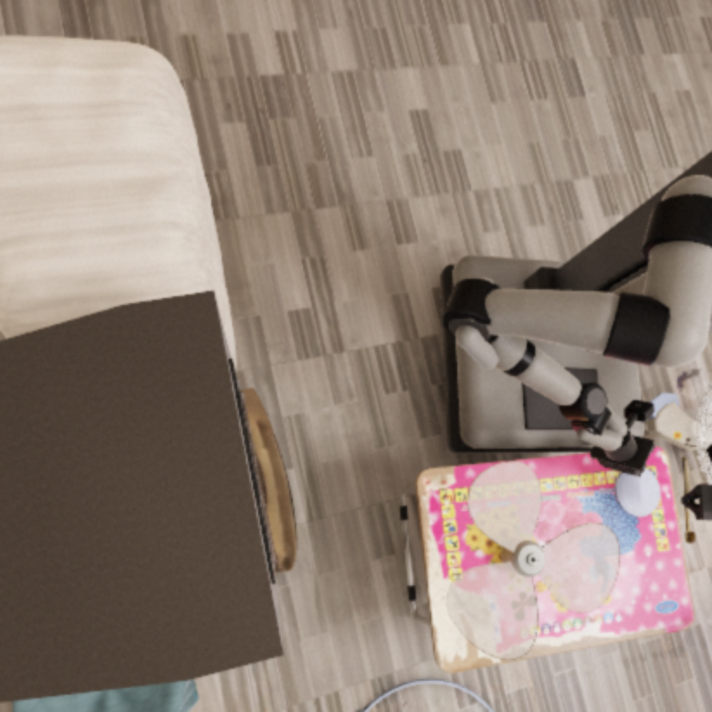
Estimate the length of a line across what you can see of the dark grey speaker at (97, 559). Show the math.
Real span ≈ 38.9 cm
Edges: (70, 320), (113, 689)
Span in pixels = √((113 − 70)² + (689 − 320)²) = 371 px
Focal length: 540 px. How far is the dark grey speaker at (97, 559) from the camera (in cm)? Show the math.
Distance = focal length × real span ÷ span in pixels = 540 × 38.9 ÷ 371 = 56.6 cm
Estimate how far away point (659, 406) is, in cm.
146.4
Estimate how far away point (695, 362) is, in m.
1.627
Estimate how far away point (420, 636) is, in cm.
133.0
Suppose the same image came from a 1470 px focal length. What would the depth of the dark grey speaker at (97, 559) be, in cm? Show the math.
Distance = focal length × real span ÷ span in pixels = 1470 × 38.9 ÷ 371 = 154.1 cm
